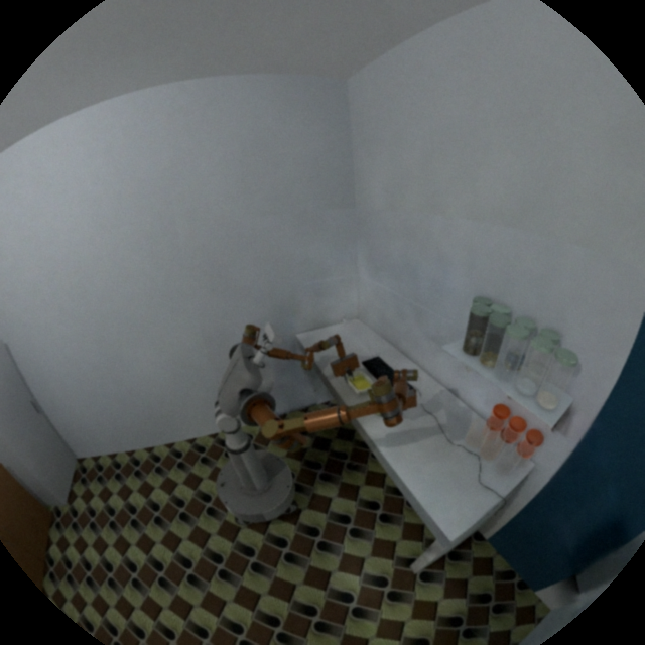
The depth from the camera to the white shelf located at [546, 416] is 0.68 m.
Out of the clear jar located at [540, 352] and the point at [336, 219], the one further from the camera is the point at [336, 219].
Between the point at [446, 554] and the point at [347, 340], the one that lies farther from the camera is the point at [347, 340].
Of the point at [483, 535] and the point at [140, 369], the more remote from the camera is the point at [140, 369].
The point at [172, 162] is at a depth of 1.38 m.
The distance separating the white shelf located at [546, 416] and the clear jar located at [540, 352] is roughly 0.24 m.
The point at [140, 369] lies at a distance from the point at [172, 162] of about 1.61 m.
